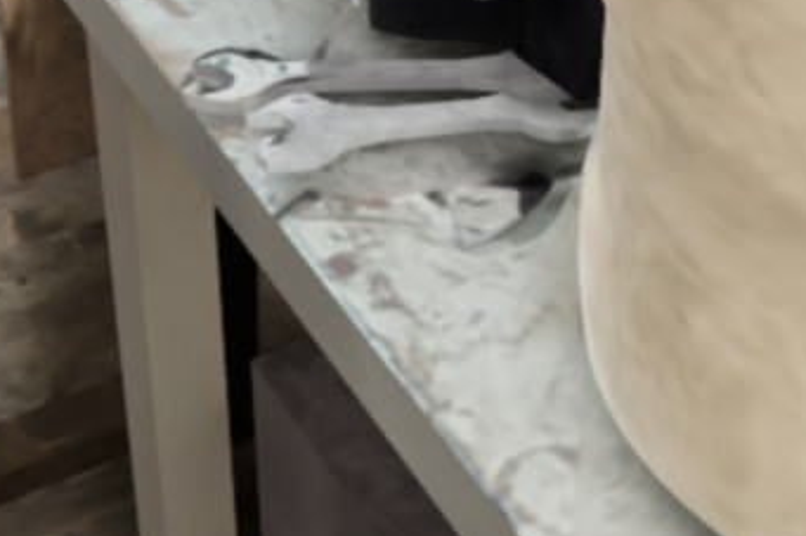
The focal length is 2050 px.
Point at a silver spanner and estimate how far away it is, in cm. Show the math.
Location: (249, 86)
Opposite edges: (227, 81), (550, 81)
Size in pixels = 550 - 227 = 323 px
True size ≈ 12.7 cm
Distance = focal length · true size / size in pixels = 2050 · 12.7 / 323 = 80.6 cm
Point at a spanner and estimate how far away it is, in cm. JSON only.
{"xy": [343, 123], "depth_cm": 78.7}
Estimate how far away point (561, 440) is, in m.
0.66
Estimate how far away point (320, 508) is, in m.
1.15
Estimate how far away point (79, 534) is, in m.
1.50
